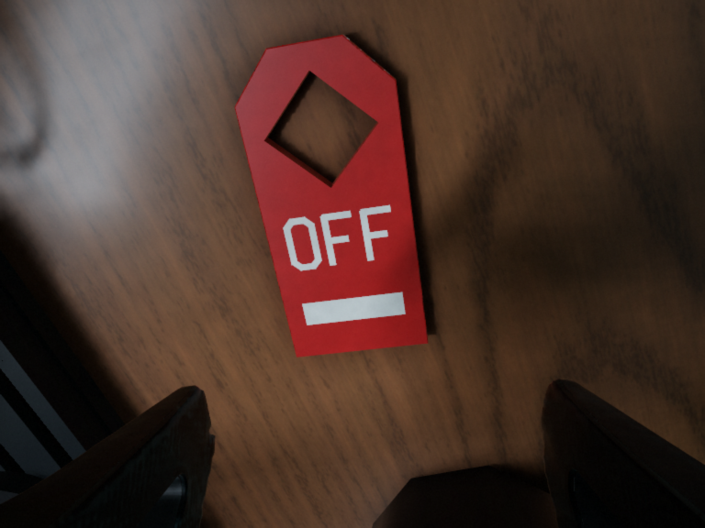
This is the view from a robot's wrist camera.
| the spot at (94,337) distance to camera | 18.1 cm. |
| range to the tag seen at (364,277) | 15.9 cm. |
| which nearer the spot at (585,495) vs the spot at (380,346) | The spot at (585,495). |
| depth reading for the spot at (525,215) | 15.3 cm. |
